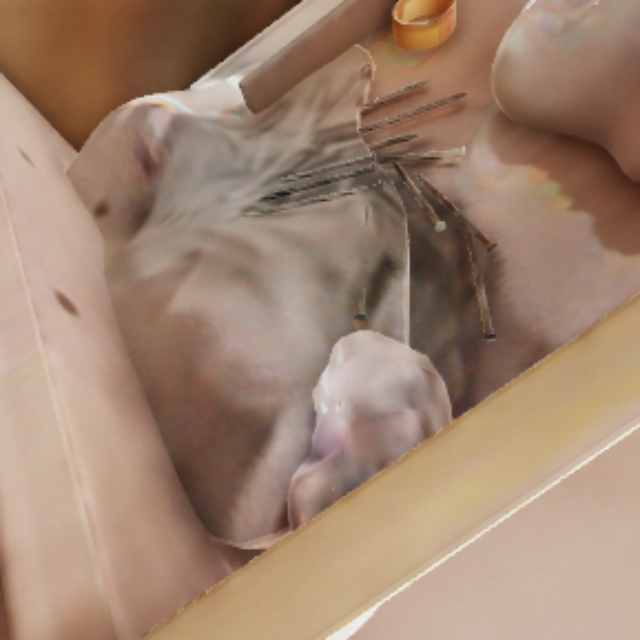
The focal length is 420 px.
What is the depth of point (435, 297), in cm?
14.2
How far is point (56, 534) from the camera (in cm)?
6.7
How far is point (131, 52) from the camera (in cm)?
21.2
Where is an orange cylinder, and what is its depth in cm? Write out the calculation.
Pixel: (413, 14)
Endpoints: (392, 23), (453, 23)
Apparent span = 453 − 392 = 61 px
Actual span ≈ 2.7 cm
Distance from the camera = focal length × actual span ÷ apparent span = 420 × 2.7 ÷ 61 = 18.6 cm
